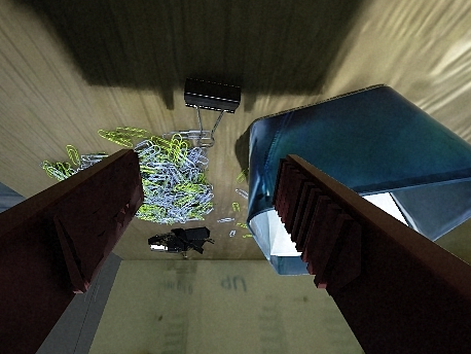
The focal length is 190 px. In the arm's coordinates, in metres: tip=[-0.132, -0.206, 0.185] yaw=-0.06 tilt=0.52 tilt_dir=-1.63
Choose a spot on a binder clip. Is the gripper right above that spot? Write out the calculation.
Binder clip: pixel (219, 92)
Spot straight below the gripper: (213, 63)
Gap right in the picture: about 0.005 m
Gap up in the picture: about -0.015 m
Picture right, in the arm's axes = (cos(yaw), sin(yaw)) = (cos(-0.06), sin(-0.06)) = (0.998, -0.060)
Picture up, in the arm's axes = (-sin(yaw), cos(yaw)) = (0.060, 0.998)
Move = gap right * picture right + gap up * picture up = 0.005 * (0.998, -0.060) + (-0.015) * (0.060, 0.998) = (0.004, -0.015) m
New position = tip + move = (-0.132, -0.206) + (0.004, -0.015) = (-0.128, -0.221) m
Length of the move = sqrt(0.004^2 + (-0.015)^2) = 0.016 m
Lined up (within 0.02 m)? 0.016 < 0.02, so yes
